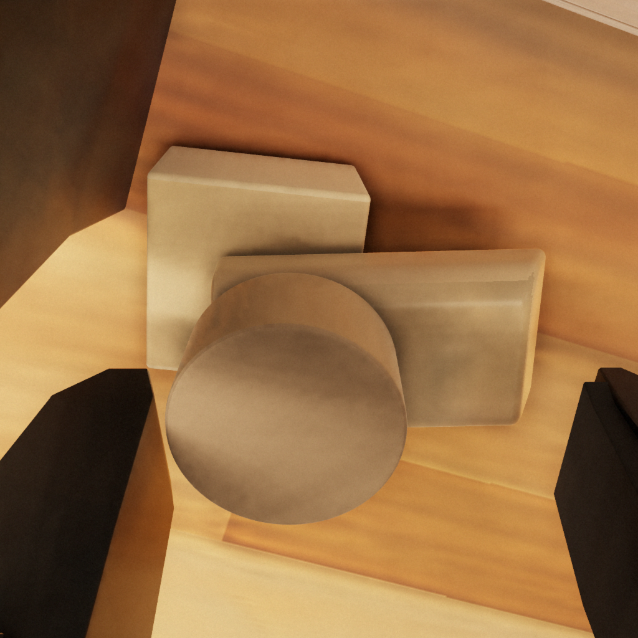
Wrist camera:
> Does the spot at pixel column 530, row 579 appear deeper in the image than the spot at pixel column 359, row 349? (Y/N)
Y
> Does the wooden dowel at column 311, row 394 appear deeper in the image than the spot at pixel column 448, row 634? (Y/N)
N
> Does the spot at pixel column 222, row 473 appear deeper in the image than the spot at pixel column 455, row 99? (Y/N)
N
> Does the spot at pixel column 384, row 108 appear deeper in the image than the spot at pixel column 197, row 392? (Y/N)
Y
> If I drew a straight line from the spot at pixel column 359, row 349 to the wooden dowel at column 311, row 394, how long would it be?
around 0.7 centimetres
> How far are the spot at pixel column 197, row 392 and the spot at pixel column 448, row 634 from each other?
around 10.3 centimetres
